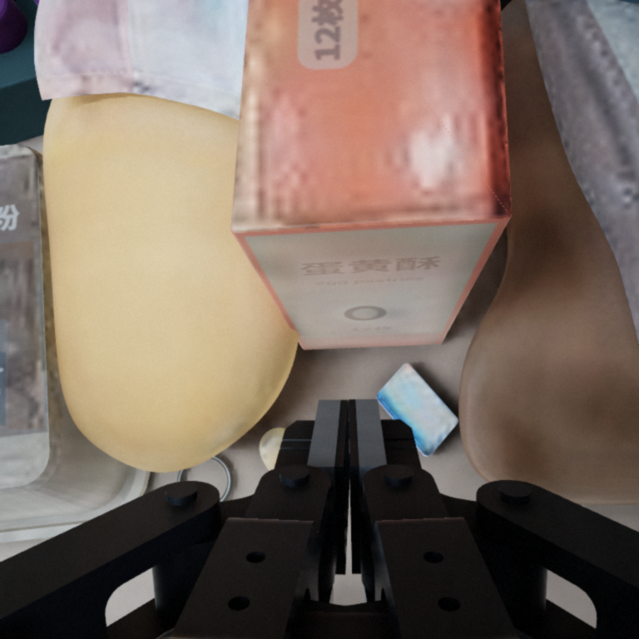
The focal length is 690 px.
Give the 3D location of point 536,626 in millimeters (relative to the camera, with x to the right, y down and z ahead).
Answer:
(34, 48, 108)

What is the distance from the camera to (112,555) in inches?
3.78

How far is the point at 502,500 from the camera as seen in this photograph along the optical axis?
10.8cm

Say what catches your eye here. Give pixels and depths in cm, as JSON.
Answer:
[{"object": "orange box", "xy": [364, 89], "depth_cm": 16.3}]

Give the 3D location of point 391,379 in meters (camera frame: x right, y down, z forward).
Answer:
(0.032, 0.026, 0.301)

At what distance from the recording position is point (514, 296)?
0.249 meters

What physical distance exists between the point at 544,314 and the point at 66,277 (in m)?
0.173

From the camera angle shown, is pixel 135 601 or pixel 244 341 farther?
pixel 135 601

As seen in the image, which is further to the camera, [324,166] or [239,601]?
[324,166]

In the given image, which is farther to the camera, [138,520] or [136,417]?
[136,417]

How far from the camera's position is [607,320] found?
231 mm

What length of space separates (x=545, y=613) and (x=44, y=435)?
20.7 cm

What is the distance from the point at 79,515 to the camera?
307 mm

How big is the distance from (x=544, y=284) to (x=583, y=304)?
0.015m

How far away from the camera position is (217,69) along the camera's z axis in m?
0.247

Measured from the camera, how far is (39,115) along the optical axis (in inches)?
13.20

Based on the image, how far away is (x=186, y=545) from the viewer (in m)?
0.105

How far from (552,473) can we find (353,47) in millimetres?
163
